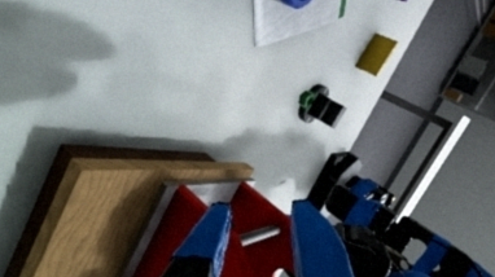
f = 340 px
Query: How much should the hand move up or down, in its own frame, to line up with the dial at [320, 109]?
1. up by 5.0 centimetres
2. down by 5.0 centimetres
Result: 2
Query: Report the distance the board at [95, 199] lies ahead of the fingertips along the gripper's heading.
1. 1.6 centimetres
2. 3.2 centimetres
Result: 1
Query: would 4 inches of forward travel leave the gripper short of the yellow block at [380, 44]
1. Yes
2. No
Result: 1
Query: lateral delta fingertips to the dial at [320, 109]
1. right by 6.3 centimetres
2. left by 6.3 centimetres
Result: 1
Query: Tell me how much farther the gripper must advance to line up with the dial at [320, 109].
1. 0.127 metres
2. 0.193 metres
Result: 2
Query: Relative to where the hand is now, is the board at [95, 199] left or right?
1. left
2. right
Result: 1
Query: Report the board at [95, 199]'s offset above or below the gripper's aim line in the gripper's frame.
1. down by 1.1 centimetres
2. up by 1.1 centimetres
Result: 1
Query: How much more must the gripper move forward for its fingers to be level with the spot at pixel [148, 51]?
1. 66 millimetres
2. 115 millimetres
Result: 1
